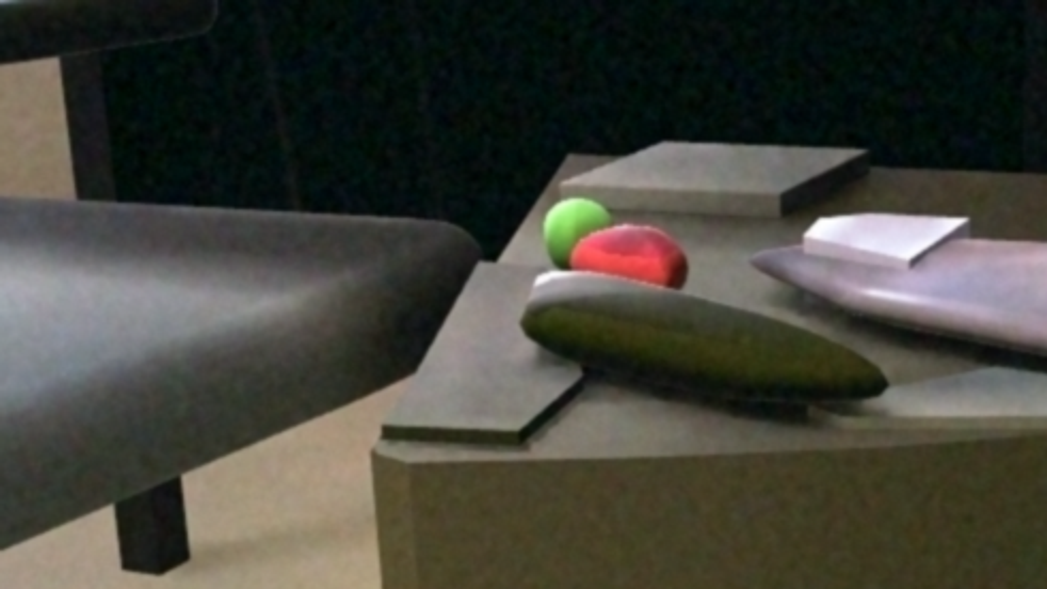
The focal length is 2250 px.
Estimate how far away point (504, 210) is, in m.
2.037
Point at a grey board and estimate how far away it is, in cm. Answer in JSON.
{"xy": [442, 402], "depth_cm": 71.7}
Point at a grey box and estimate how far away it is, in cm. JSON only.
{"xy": [779, 173], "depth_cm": 102.7}
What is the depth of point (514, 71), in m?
1.995
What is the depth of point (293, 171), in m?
2.119
